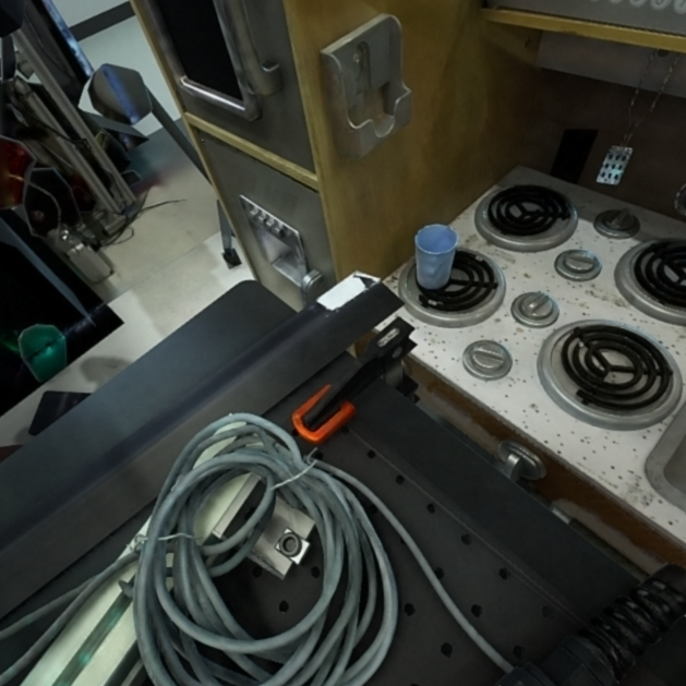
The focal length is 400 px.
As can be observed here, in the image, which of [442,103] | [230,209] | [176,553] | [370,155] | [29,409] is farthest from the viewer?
[29,409]

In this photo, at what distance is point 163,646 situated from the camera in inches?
6.80

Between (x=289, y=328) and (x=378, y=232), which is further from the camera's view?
(x=378, y=232)

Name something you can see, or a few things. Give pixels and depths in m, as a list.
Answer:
- stove knob (486, 354): 0.454 m
- grey cable (151, 601): 0.178 m
- hob knob (534, 305): 0.480 m
- long dark panel (273, 362): 0.320 m

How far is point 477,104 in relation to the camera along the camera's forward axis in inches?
19.76

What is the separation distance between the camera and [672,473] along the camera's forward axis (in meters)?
0.433

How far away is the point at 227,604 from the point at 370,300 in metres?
0.245

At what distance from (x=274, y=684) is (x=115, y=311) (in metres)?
1.508

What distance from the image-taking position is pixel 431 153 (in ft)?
1.601

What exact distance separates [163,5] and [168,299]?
3.691 feet

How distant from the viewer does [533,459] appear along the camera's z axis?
1.389 feet

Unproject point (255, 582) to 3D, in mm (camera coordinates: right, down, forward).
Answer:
(-52, 144, 228)

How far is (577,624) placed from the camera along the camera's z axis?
199 millimetres

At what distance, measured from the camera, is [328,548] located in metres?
0.207

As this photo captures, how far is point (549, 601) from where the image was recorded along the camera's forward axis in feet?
0.675

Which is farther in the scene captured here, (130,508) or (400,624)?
(130,508)

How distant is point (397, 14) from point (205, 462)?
382 mm

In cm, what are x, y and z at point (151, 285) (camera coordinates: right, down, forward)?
(-71.5, -21.0, 148.1)
